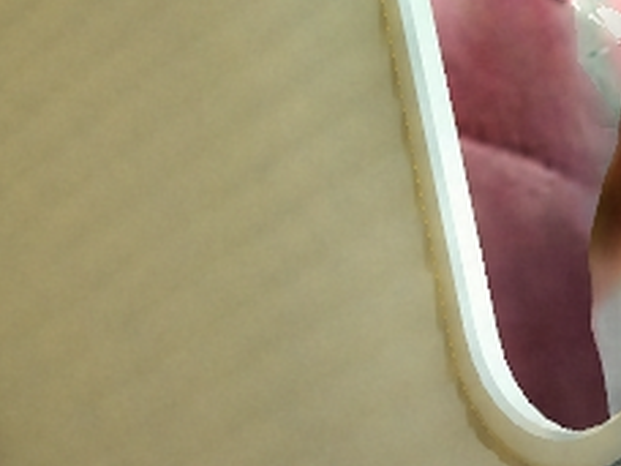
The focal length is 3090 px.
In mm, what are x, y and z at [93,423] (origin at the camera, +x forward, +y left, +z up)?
(358, 25, -22)

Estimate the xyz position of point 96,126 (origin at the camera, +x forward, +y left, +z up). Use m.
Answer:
(0.362, 0.025, 0.012)

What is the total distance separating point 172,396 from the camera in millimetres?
344

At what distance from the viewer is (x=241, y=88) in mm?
337

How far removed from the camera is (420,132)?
307 millimetres

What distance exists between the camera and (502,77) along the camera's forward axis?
342mm

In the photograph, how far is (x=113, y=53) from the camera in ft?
1.180

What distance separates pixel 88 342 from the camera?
36.0 cm

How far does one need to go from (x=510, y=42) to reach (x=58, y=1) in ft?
0.194

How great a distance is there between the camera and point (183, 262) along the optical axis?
344mm

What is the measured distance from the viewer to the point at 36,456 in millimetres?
368

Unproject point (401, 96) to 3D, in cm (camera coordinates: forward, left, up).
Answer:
(31.1, -0.9, 1.4)

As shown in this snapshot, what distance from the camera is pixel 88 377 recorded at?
0.359 meters
